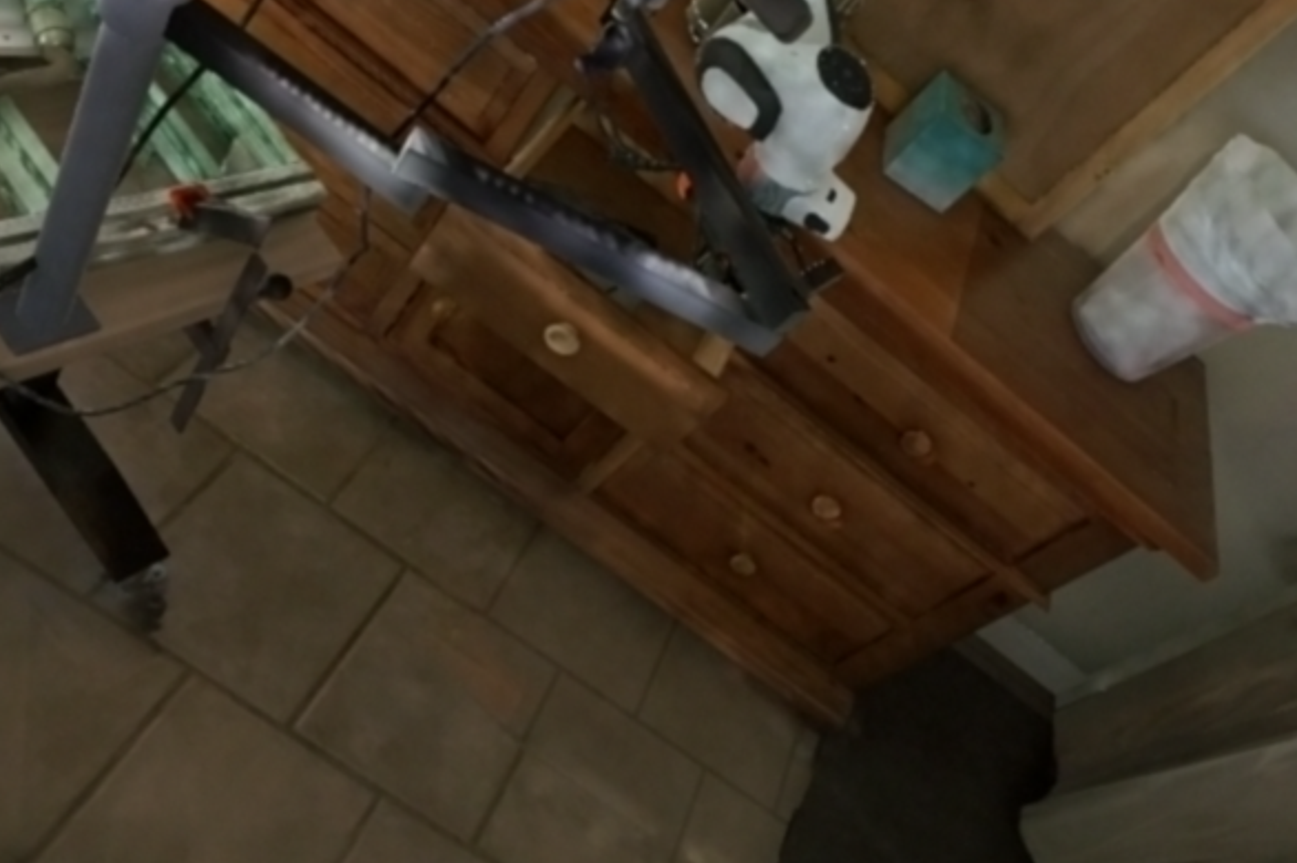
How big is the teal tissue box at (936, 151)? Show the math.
True size ≈ 17.6 cm
Edges: (900, 188), (986, 101)
Size in pixels = sqrt((986 - 900)^2 + (188 - 101)^2) = 122 px
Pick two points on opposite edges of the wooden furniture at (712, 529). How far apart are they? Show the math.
True size ≈ 52.8 cm
Edges: (623, 462), (865, 643)
Size in pixels = sqrt((865 - 623)^2 + (643 - 462)^2) = 302 px
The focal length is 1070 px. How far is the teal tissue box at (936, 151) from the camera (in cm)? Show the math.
Depth = focal length * true size / size in pixels = 1070 * 17.6 / 122 = 154.4 cm
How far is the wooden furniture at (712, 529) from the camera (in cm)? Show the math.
Depth = focal length * true size / size in pixels = 1070 * 52.8 / 302 = 187.1 cm
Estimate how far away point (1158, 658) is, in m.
2.306
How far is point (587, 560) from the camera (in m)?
1.918
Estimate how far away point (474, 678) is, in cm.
167.3
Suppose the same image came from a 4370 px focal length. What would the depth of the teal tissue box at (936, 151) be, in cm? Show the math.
Depth = focal length * true size / size in pixels = 4370 * 17.6 / 122 = 630.4 cm
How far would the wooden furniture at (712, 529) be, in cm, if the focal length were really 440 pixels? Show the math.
Depth = focal length * true size / size in pixels = 440 * 52.8 / 302 = 76.9 cm
